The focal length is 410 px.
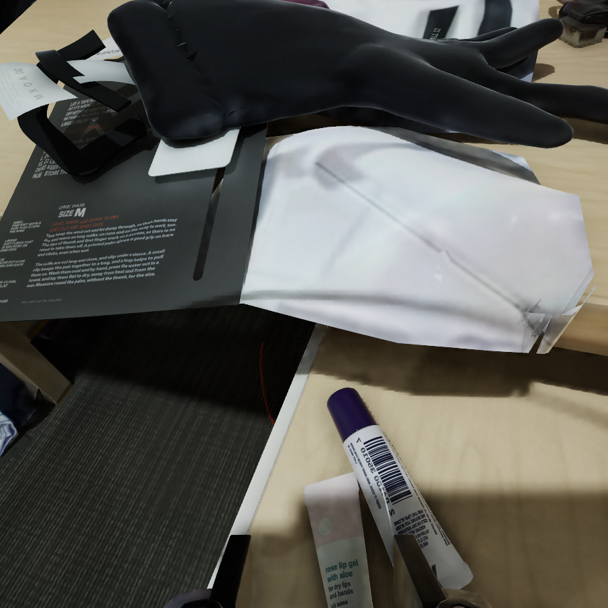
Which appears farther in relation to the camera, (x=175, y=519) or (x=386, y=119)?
(x=175, y=519)

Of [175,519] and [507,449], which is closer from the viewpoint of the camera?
[507,449]

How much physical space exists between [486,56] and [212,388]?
0.92 m

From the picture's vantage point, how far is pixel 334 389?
0.665 feet

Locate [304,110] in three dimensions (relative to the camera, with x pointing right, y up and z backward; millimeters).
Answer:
(0, 82, -177)

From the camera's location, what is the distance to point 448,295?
0.439ft

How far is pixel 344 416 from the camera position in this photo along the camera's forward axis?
17.4 cm

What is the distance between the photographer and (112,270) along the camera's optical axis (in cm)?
16.1

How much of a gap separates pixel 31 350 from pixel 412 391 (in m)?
0.97

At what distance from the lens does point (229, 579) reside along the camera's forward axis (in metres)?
0.11

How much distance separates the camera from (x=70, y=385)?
103.4cm

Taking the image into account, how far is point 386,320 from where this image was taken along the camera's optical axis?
135 millimetres

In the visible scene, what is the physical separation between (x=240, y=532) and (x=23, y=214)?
171 millimetres

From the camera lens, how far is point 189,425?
0.94m

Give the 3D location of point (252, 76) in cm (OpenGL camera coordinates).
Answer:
(-2.2, 9.6, -17.6)

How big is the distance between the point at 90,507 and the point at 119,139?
0.89 m

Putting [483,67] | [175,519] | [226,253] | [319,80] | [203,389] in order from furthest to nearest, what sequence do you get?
[203,389], [175,519], [483,67], [319,80], [226,253]
